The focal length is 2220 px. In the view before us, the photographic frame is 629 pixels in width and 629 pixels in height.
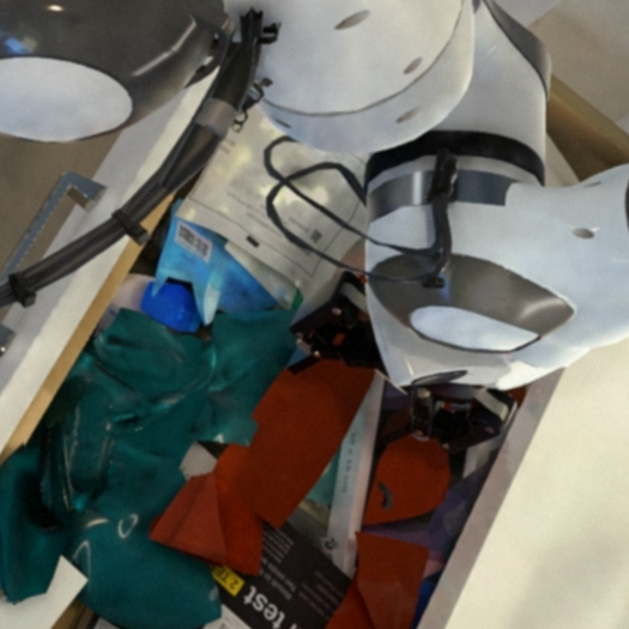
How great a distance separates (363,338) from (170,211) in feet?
0.729

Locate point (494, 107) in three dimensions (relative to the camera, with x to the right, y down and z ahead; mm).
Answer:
(95, -110, 1176)

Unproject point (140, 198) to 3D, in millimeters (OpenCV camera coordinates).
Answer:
(-65, -44, 833)

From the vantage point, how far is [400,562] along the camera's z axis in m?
1.491

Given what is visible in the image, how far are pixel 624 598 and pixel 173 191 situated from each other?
2.316 feet

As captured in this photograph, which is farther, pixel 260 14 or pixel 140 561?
pixel 140 561

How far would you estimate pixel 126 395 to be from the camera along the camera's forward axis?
1460 mm

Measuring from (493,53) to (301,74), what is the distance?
11.03 inches

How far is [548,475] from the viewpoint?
4.758ft

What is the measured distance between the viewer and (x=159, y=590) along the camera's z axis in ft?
4.708

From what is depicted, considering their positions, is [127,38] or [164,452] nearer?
[127,38]

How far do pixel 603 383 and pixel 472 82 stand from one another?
1.236ft

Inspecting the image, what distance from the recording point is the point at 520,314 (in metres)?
1.169

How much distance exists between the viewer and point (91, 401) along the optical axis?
1.449 meters

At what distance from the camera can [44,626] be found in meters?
1.379

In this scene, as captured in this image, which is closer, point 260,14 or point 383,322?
point 260,14

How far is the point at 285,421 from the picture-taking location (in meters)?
1.502
